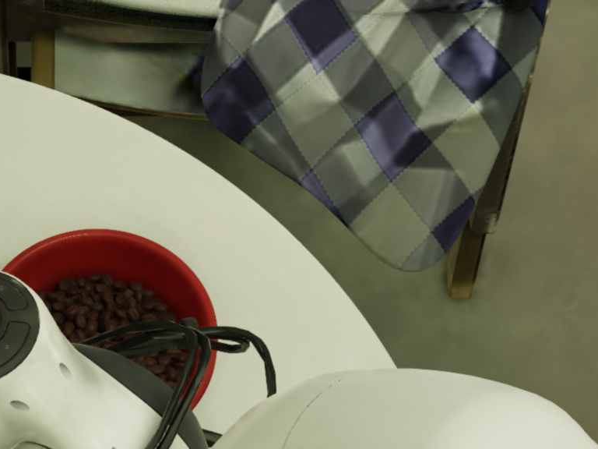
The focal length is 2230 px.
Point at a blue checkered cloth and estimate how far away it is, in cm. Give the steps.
Location: (418, 146)
Edges: (226, 136), (505, 136)
Apparent size = 505 − 226 = 279 px
Physical size ≈ 24.1 cm
Depth = focal length × physical size / apparent size = 2230 × 24.1 / 279 = 192.6 cm
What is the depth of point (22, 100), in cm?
169.4
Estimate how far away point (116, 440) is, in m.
1.106
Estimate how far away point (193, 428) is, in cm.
113.4
